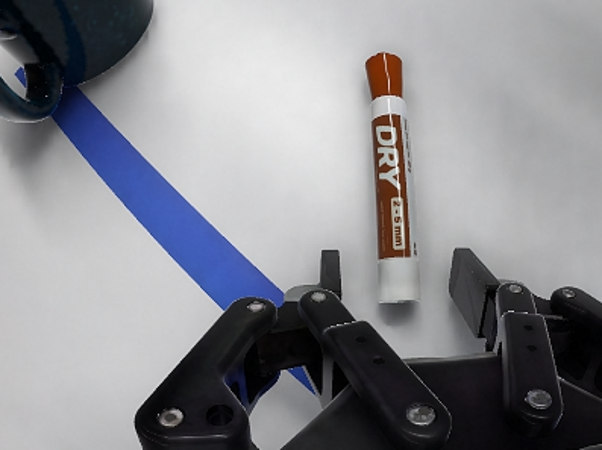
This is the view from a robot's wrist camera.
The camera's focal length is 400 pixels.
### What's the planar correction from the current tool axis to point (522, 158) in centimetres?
7.3 cm to the right, 4.4 cm up.

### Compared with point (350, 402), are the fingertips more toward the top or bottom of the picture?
Top.

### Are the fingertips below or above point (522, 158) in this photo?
Below.

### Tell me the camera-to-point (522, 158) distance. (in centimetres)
18.6 cm.

